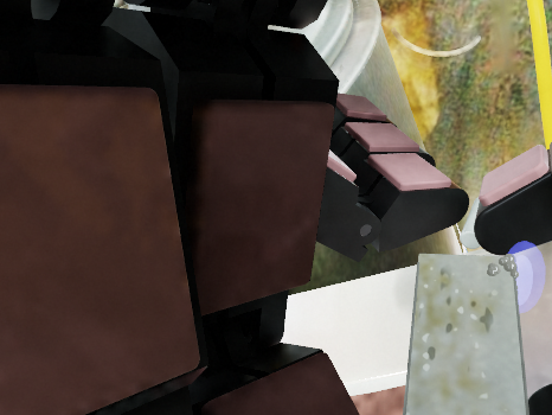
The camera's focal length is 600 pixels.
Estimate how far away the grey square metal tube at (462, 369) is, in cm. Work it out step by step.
Real size ≈ 2.0 cm
Endpoints: (407, 368), (525, 372)
Apparent size = sqrt((525 - 407)^2 + (372 - 368)^2) = 118 px
Depth = focal length * real size / apparent size = 600 * 2.0 / 118 = 10.2 cm
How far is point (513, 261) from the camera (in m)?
0.13
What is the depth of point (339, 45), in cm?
45.8
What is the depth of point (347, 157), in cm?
21.5
